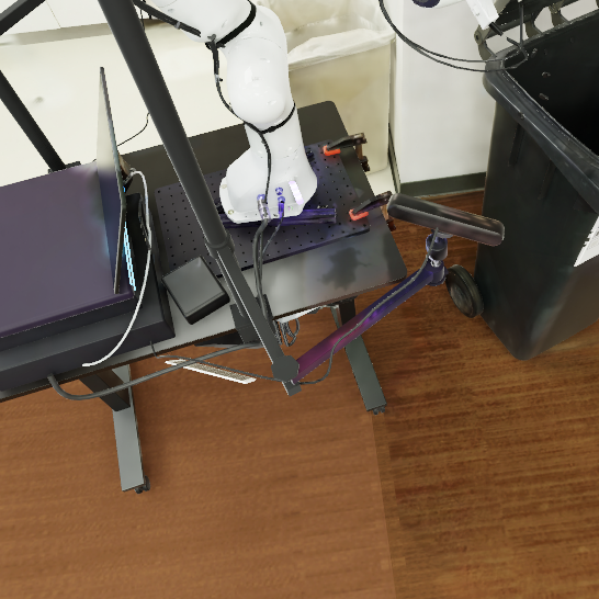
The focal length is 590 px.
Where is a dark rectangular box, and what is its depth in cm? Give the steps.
Pixel: (195, 292)
Endpoints: (181, 266), (210, 313)
Size in the image = sqrt((210 - 181)^2 + (313 - 266)^2) = 55 px
Actual size ≈ 11.9 cm
Distance from the camera = focal length * actual size / size in the image = 590 * 11.9 / 55 = 127.7 cm
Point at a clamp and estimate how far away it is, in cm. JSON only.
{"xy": [331, 149], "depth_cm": 147.2}
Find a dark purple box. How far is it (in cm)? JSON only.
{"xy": [34, 279], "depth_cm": 113.7}
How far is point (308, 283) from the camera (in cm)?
129.9
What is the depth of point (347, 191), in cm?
141.2
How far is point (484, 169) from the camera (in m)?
2.366
